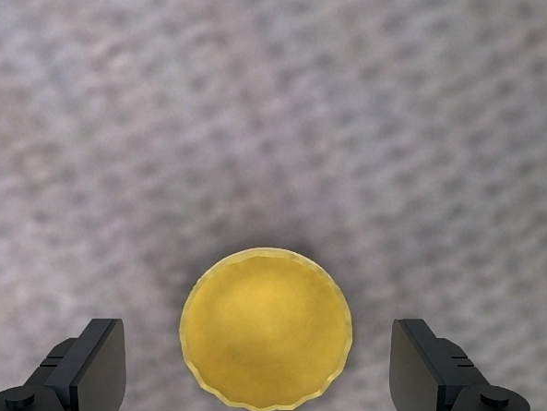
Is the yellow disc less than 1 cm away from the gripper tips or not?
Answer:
nope
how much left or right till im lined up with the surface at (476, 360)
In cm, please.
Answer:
6.9 to the right
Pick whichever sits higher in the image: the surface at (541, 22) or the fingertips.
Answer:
the surface at (541, 22)
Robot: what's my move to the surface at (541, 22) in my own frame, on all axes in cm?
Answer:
7.8 to the right, 8.4 up, 2.8 forward
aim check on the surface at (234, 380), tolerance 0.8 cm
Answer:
nope
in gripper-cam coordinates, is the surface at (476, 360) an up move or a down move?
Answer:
down
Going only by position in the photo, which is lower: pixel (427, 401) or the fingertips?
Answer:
pixel (427, 401)
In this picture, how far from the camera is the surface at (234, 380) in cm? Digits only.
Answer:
17.1
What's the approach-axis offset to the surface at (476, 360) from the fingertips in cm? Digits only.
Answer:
2.9
